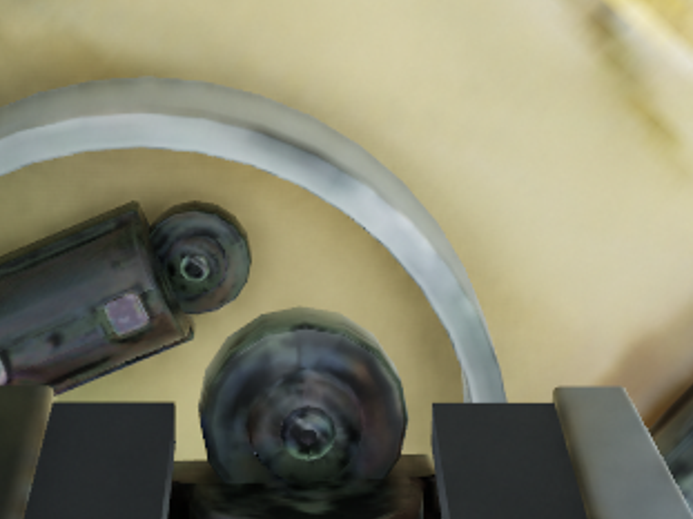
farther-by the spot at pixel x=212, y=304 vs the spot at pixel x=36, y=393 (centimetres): 12.1
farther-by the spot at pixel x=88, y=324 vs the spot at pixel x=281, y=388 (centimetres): 11.4
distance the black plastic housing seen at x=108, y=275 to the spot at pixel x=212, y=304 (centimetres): 1.5
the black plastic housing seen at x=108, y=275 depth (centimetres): 24.8
